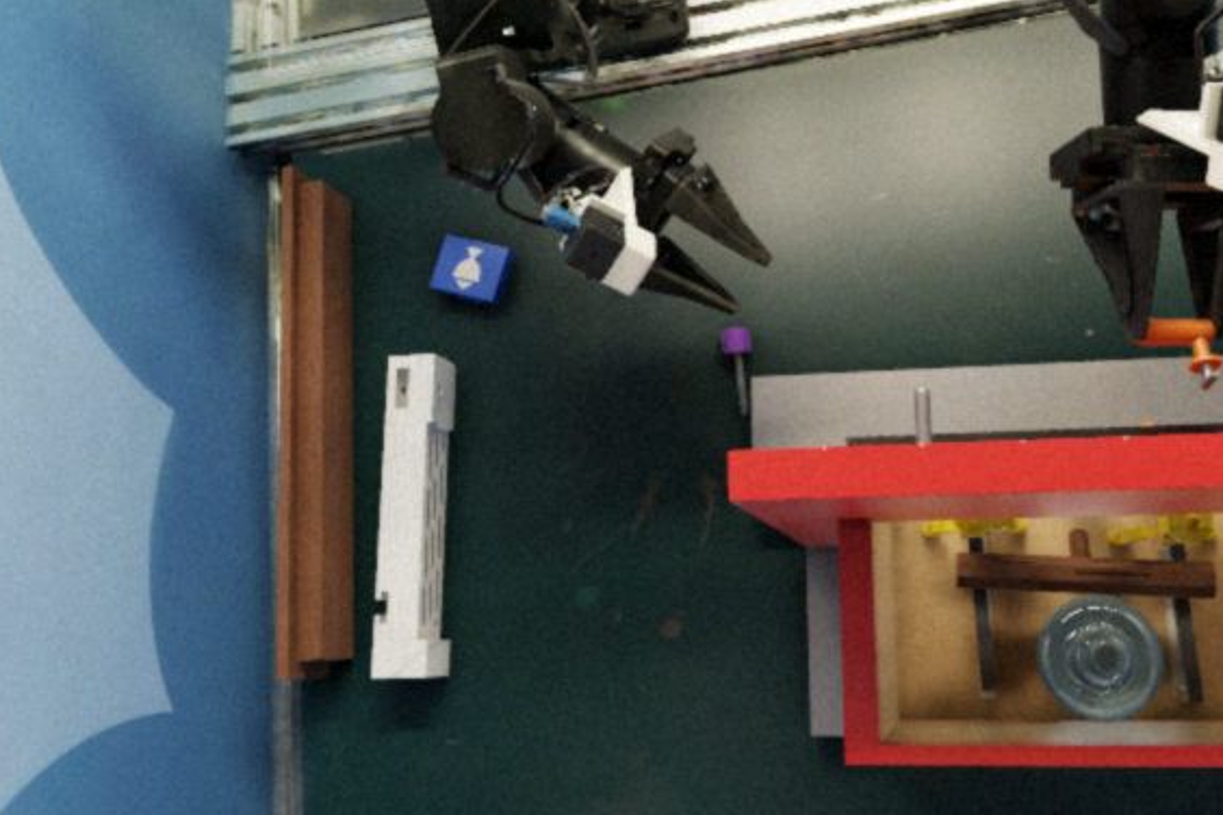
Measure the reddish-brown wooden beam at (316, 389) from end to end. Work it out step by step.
Physical size ~ 38.3 cm
Endpoints: (314, 678), (319, 182)
Size in the image = sqrt((319 - 314)**2 + (678 - 182)**2) = 496 px
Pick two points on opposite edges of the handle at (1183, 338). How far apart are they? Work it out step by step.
Physical size ~ 3.8 cm
Endpoints: (1153, 318), (1220, 364)
Size in the image = sqrt((1220 - 1153)**2 + (364 - 318)**2) = 81 px
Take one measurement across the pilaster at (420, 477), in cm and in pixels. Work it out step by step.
Physical size ~ 23.8 cm
Endpoints: (409, 678), (427, 353)
Size in the image = sqrt((427 - 409)**2 + (678 - 353)**2) = 325 px
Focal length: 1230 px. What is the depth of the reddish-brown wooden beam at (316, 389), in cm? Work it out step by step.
Depth = focal length * physical size / size in the image = 1230 * 38.3 / 496 = 95.0 cm
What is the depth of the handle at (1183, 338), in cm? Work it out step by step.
Depth = focal length * physical size / size in the image = 1230 * 3.8 / 81 = 57.7 cm
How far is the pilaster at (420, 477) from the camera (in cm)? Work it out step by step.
Depth = focal length * physical size / size in the image = 1230 * 23.8 / 325 = 90.1 cm
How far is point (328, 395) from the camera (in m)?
0.951
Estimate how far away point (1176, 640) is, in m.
0.808
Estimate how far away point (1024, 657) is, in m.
0.822
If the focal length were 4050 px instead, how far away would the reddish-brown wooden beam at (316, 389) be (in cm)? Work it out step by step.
Depth = focal length * physical size / size in the image = 4050 * 38.3 / 496 = 312.7 cm
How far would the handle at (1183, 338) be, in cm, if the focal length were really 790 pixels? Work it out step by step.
Depth = focal length * physical size / size in the image = 790 * 3.8 / 81 = 37.1 cm
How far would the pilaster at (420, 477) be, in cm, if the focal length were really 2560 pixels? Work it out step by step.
Depth = focal length * physical size / size in the image = 2560 * 23.8 / 325 = 187.5 cm
